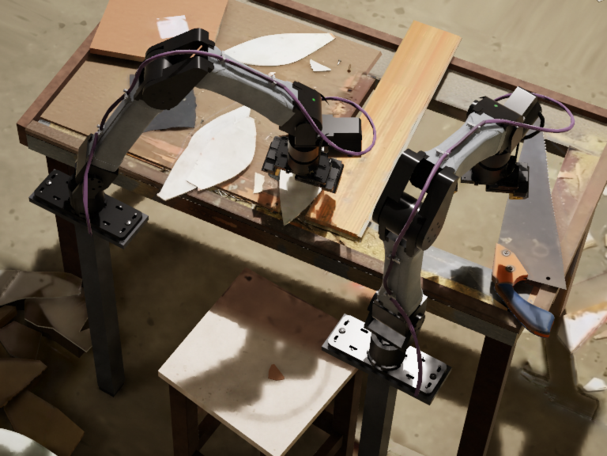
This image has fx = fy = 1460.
Question: I need to know if the hand saw at <530, 251> is closer than 2 metres to the camera.
Answer: No.

Question: Verify: point <321, 56> has smaller depth from the camera than point <510, 104>.
Answer: No.

Question: Using depth, how far is the stool at <221, 378> from the white petal cutout at <258, 55>? Report lengths in m.
Answer: 0.68

